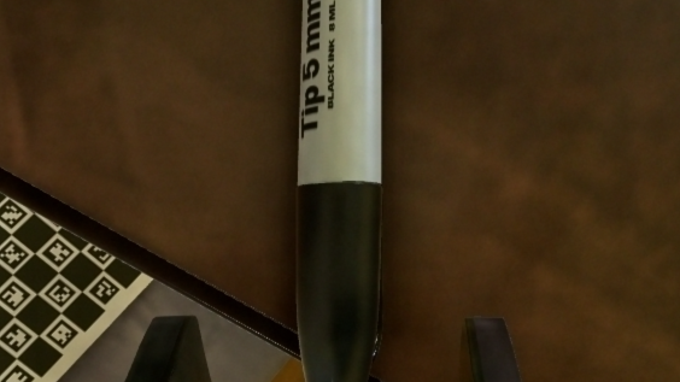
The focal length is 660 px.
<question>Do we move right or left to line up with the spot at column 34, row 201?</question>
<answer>Left, judging by the image.</answer>
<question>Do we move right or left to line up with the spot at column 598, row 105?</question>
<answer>Right, judging by the image.</answer>
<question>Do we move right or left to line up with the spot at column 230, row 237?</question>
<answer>Left, judging by the image.</answer>
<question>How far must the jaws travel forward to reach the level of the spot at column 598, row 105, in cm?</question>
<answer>Approximately 6.5 centimetres.</answer>
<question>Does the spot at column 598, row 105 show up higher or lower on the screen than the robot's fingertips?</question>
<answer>The spot at column 598, row 105 is higher in the 2D image.</answer>
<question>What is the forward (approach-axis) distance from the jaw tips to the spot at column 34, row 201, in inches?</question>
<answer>Looks like 2.3 inches.</answer>
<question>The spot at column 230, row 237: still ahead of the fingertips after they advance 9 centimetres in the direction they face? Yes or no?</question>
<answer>no</answer>
